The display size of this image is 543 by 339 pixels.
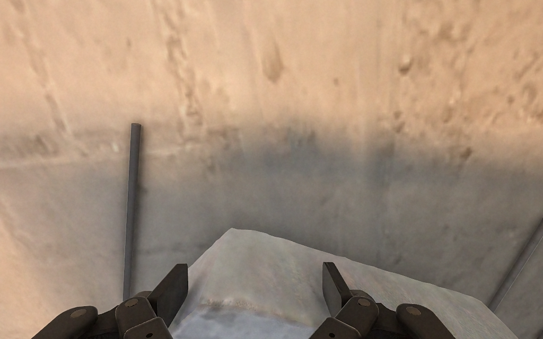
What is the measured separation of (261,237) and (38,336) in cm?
12.1

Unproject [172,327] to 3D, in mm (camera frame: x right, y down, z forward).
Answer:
(-55, 87, 123)

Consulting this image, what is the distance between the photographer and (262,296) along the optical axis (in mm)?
125

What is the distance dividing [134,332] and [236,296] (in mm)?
53

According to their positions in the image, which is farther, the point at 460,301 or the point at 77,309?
the point at 460,301

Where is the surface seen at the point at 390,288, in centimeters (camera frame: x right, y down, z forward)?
(9.1, 9.1, 17.1)

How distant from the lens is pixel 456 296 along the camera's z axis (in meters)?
0.192

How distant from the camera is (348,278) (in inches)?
6.43

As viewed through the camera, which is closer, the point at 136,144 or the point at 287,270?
the point at 287,270

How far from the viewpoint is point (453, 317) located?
164 mm

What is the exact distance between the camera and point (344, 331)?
7.6 cm

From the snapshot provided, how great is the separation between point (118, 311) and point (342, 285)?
10.2 cm

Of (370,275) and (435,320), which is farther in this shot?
(370,275)

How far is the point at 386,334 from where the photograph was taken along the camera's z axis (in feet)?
0.292

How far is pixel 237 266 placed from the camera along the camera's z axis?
0.141 meters

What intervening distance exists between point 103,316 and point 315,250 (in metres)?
0.143

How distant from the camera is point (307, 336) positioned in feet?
0.398
